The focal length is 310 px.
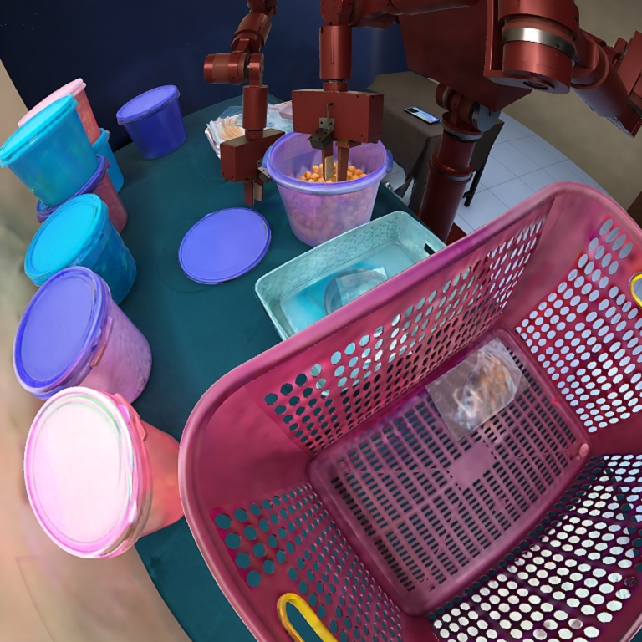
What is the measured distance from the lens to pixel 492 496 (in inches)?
15.53

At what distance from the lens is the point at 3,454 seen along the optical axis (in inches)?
10.70

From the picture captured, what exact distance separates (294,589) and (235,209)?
698 mm

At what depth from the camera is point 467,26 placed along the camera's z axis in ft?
1.199

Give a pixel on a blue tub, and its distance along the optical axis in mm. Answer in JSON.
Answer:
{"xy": [64, 170], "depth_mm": 447}

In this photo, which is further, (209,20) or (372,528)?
(209,20)

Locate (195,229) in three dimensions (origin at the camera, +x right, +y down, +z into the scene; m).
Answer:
(-0.286, -0.208, 0.657)

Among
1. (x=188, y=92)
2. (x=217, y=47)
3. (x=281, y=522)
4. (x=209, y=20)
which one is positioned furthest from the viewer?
(x=188, y=92)

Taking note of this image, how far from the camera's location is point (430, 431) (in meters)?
0.458

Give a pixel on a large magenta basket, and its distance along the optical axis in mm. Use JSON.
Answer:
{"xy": [229, 471], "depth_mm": 229}

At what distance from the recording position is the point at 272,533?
0.748ft

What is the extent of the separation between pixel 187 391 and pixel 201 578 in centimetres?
32.4

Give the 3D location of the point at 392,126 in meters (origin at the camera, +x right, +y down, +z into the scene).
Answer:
(0.319, -0.867, 1.196)

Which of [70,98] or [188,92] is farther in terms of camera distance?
[188,92]

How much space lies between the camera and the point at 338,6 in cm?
27.4

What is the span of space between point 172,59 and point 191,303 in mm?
982

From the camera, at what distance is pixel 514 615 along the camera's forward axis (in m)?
0.282

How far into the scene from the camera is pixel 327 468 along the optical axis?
44.4 cm

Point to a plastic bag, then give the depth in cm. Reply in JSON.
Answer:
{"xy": [491, 383], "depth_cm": 44.8}

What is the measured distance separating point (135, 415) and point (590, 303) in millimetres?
631
